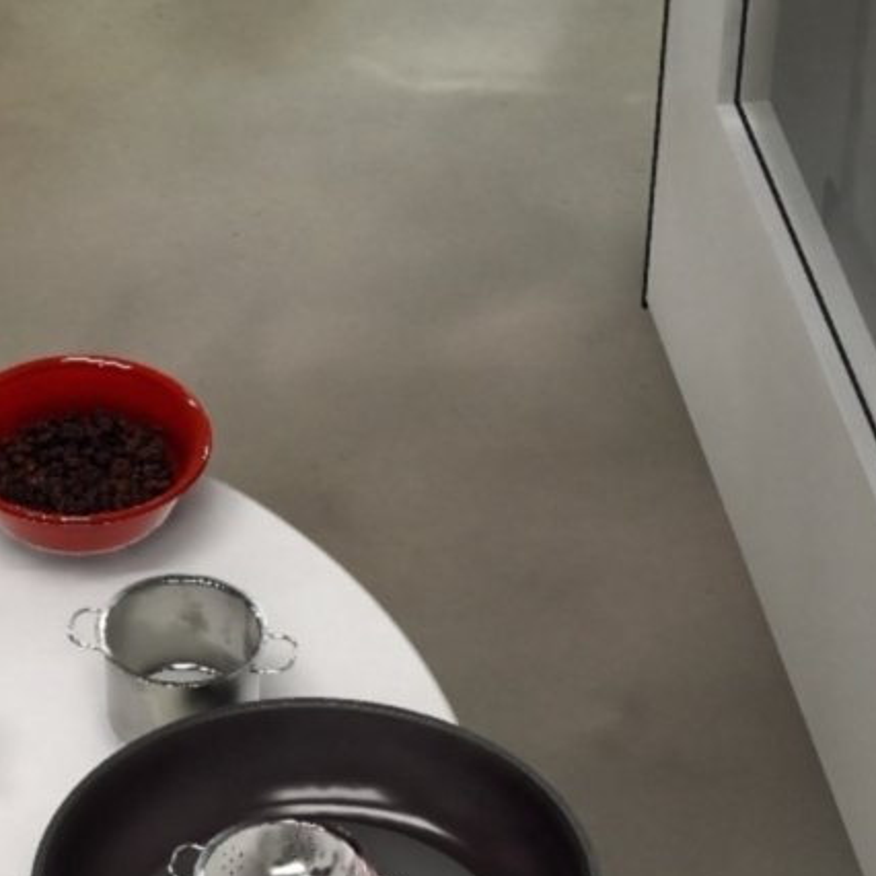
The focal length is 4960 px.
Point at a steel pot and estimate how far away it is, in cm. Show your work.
Location: (206, 634)
Edges: (105, 671), (267, 618)
Size in the image = sqrt((267 - 105)**2 + (671 - 618)**2) = 170 px
True size ~ 9.9 cm
Depth = focal length * true size / size in the image = 4960 * 9.9 / 170 = 288.8 cm
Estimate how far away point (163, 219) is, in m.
4.52
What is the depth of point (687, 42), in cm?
416.0
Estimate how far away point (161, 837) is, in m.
2.82
